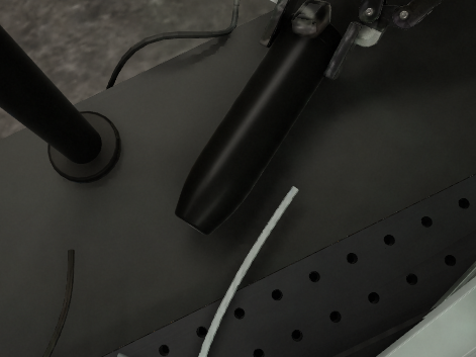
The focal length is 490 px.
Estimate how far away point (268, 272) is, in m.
0.318
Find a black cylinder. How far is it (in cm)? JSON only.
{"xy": [310, 51], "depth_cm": 29.9}
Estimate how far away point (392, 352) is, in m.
0.250
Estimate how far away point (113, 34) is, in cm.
139.0
